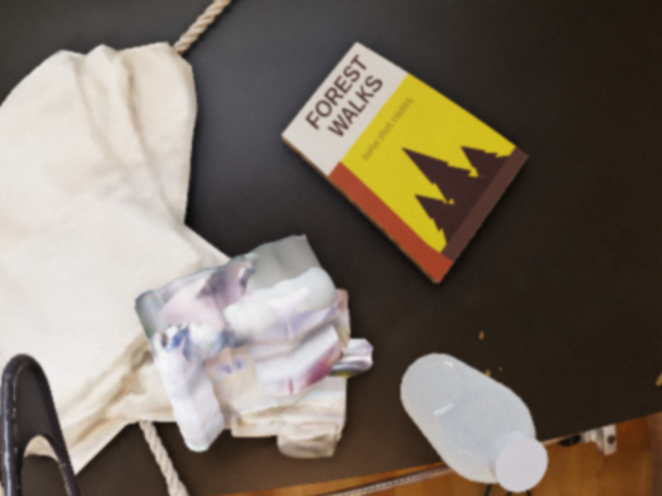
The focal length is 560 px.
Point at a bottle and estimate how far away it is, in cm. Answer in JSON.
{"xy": [485, 445], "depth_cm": 27.9}
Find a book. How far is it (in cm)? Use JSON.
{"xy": [360, 121], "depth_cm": 42.0}
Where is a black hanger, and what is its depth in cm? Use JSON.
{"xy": [29, 386], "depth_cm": 25.2}
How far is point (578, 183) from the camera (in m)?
0.434
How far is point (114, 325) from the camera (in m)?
0.407
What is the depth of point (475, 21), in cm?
42.2
